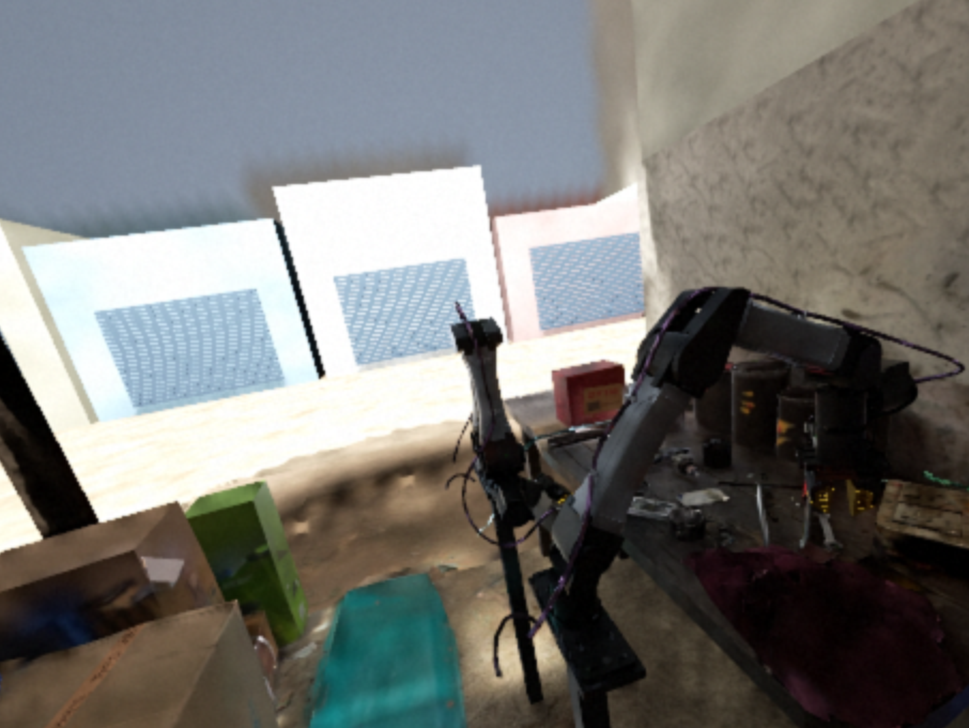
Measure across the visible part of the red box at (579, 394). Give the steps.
True size ≈ 22.5 cm
Edge pixels: (554, 398), (626, 388)
Size in pixels = sqrt((626 - 554)^2 + (398 - 388)^2) = 73 px
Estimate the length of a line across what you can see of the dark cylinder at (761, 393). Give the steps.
True size ≈ 21.9 cm
Edge pixels: (761, 359), (761, 449)
Size in pixels = 449 - 359 = 90 px
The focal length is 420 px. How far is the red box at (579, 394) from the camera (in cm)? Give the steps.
Distance from the camera = focal length * true size / size in pixels = 420 * 22.5 / 73 = 129.5 cm
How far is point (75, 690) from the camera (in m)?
0.835
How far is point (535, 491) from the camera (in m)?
0.862
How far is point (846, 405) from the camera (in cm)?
56.5
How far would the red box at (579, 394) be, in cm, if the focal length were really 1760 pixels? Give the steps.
Distance from the camera = focal length * true size / size in pixels = 1760 * 22.5 / 73 = 542.5 cm
